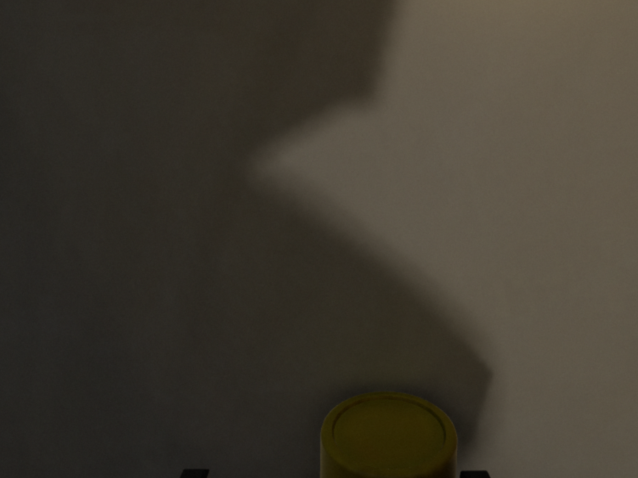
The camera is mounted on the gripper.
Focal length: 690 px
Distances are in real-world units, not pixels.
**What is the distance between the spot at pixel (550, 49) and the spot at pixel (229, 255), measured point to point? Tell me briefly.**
They're about 91 mm apart.

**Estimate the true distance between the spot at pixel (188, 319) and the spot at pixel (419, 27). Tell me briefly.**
About 97 mm, straight-line.

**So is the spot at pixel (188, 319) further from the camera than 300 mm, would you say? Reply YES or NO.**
NO

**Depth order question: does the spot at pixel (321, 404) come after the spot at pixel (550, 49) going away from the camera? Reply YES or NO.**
YES

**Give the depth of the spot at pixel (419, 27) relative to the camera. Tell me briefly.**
The camera is 153 mm from the spot at pixel (419, 27).

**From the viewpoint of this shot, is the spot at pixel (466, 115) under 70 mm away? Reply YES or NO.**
NO

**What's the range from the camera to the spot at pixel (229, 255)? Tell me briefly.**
The spot at pixel (229, 255) sits about 180 mm away.

